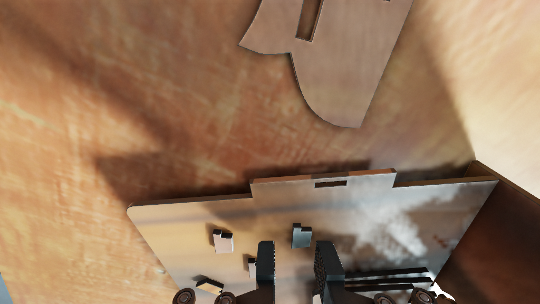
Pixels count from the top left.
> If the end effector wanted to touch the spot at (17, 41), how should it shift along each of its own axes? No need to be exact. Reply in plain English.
Using the gripper's own axes, the move from the fingertips to the spot at (17, 41) is 10 cm to the left, 9 cm up and 1 cm forward.
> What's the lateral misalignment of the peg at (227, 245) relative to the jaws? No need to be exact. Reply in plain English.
The left/right gap between the gripper fingers and the peg at (227, 245) measures 3 cm to the left.
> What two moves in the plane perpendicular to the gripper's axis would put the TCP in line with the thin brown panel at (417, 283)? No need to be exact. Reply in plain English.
Aligning the claw with the thin brown panel at (417, 283) in the gripper's own frame takes 8 cm to the right and 3 cm down.
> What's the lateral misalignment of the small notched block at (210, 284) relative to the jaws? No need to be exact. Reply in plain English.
The left/right gap between the gripper fingers and the small notched block at (210, 284) measures 5 cm to the left.
